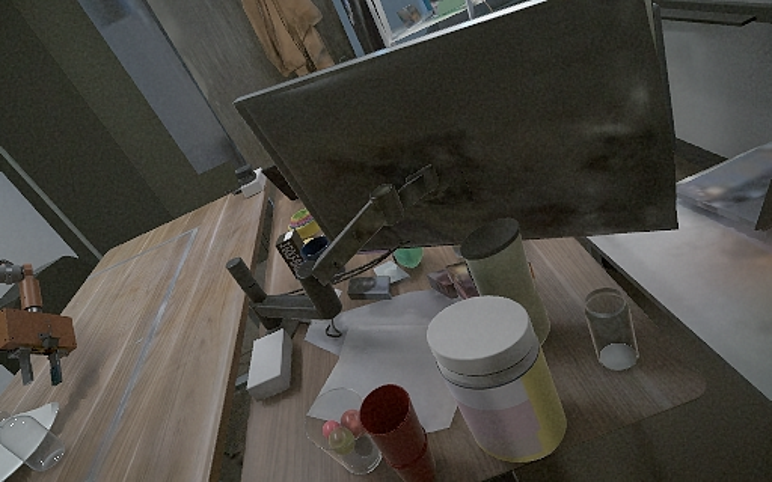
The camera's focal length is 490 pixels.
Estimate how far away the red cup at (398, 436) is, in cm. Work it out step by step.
Physical span ≈ 6.4 cm
Edge pixels: (377, 447), (422, 426)
Span in pixels = sqrt((422 - 377)^2 + (447 - 426)^2) = 50 px
Distance = focal length * physical span / span in pixels = 490 * 6.4 / 50 = 62.7 cm
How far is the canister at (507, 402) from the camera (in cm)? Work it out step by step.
Physical span ≈ 21.6 cm
Edge pixels: (466, 300), (531, 460)
Span in pixels = sqrt((531 - 466)^2 + (460 - 300)^2) = 173 px
Distance = focal length * physical span / span in pixels = 490 * 21.6 / 173 = 61.2 cm
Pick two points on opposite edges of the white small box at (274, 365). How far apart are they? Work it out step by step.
Physical span ≈ 8.3 cm
Edge pixels: (250, 364), (290, 366)
Span in pixels = sqrt((290 - 250)^2 + (366 - 364)^2) = 40 px
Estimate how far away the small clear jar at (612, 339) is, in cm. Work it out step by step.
Physical span ≈ 11.8 cm
Edge pixels: (602, 287), (619, 370)
Span in pixels = sqrt((619 - 602)^2 + (370 - 287)^2) = 85 px
Distance = focal length * physical span / span in pixels = 490 * 11.8 / 85 = 68.0 cm
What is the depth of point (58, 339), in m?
1.12
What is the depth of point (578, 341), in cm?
75.1
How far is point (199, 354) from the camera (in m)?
1.06
